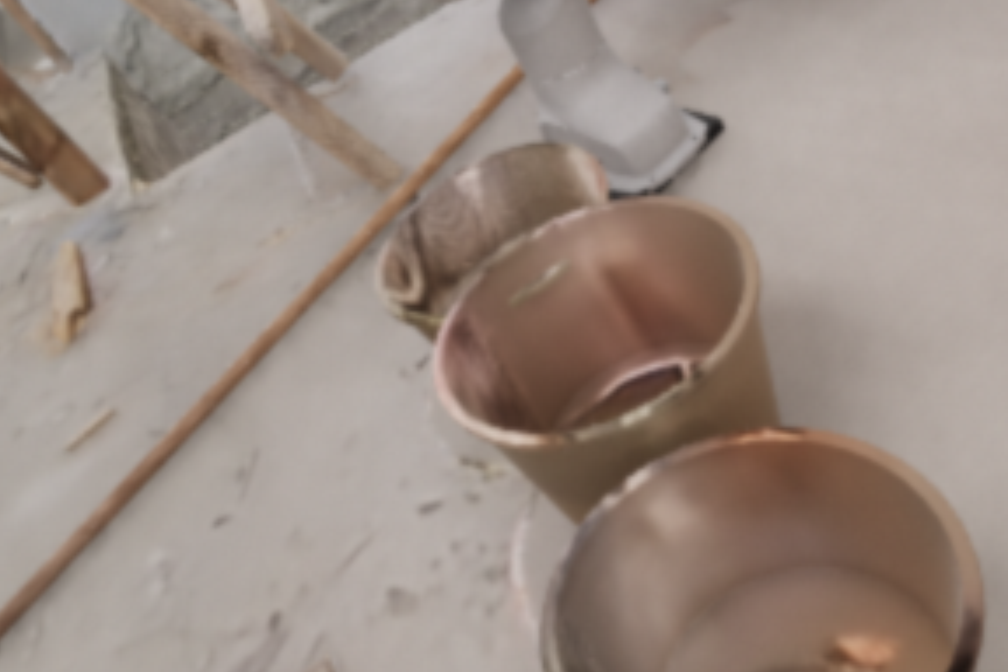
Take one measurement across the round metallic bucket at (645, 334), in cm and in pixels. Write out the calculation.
Actual size ≈ 26.7 cm
Edges: (458, 425), (759, 277)
Apparent size = √((759 − 458)² + (425 − 277)²) = 335 px
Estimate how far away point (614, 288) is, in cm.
102.7
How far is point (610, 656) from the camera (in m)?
0.747
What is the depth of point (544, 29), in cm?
123.8
